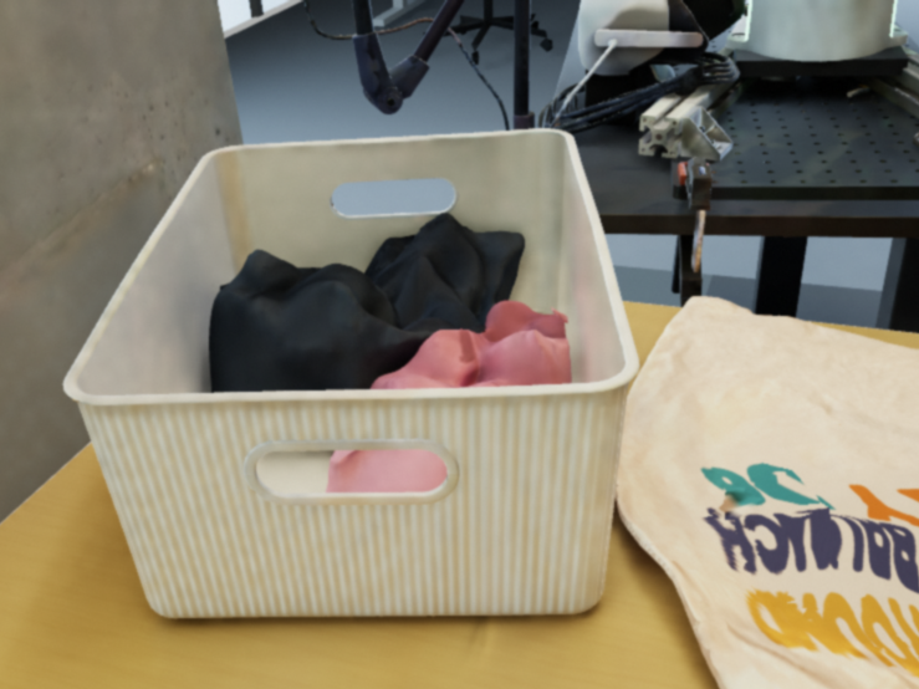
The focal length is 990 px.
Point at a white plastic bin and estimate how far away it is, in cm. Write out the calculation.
Location: (217, 532)
Endpoints: (63, 381), (637, 369)
Size in pixels = sqrt((637 - 63)^2 + (381 - 369)^2) = 574 px
Real size ≈ 29.2 cm
Distance = focal length * real size / size in pixels = 990 * 29.2 / 574 = 50.4 cm
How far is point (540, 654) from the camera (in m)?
0.54
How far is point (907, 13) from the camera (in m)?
1.42
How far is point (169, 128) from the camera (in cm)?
79.3
